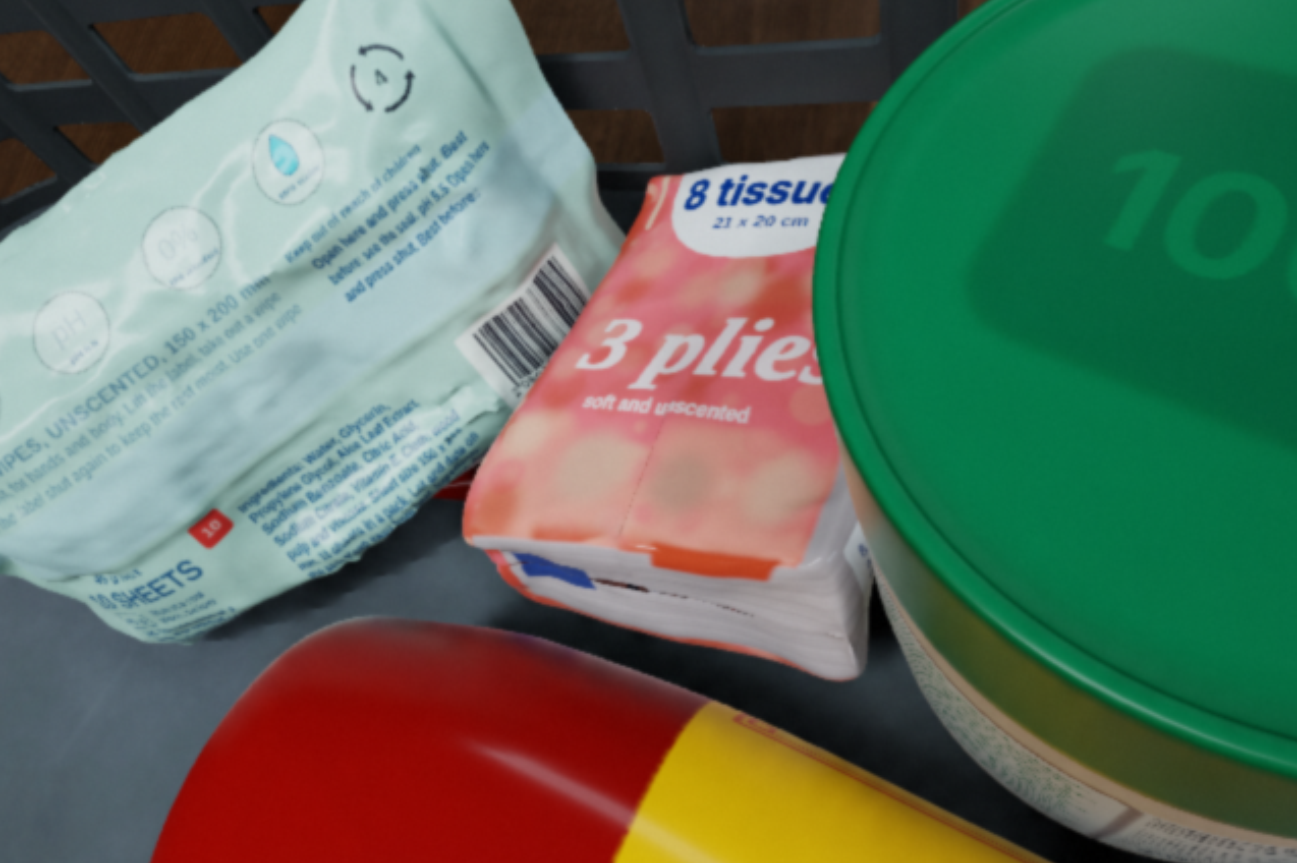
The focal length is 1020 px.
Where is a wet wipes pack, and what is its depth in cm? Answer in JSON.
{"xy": [155, 304], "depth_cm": 13.9}
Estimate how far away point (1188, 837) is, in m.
0.088
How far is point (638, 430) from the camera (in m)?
0.133
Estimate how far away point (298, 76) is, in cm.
13.6
